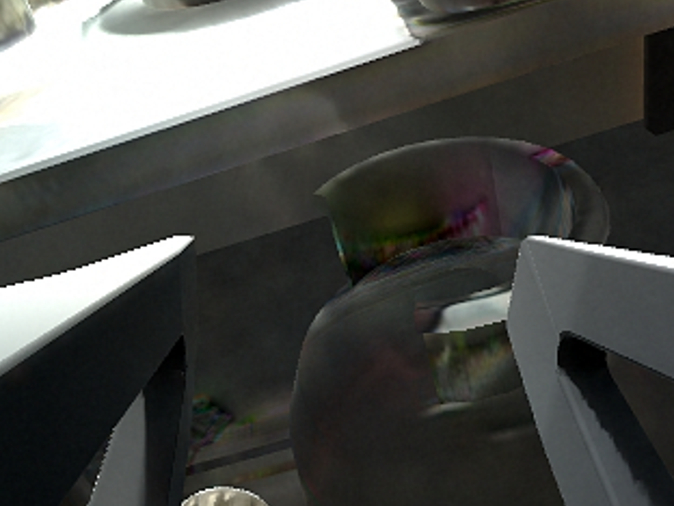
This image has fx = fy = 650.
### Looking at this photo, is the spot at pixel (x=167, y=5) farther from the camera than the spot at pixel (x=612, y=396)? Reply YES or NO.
YES.

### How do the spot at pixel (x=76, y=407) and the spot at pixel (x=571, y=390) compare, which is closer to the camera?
spot at pixel (x=76, y=407)

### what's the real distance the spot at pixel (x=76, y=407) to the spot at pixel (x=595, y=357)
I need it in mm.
63

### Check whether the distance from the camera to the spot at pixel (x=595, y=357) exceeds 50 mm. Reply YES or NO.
YES.

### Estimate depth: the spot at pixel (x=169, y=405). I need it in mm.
72

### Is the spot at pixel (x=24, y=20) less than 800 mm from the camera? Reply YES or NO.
YES.

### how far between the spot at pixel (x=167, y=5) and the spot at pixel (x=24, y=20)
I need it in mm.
181

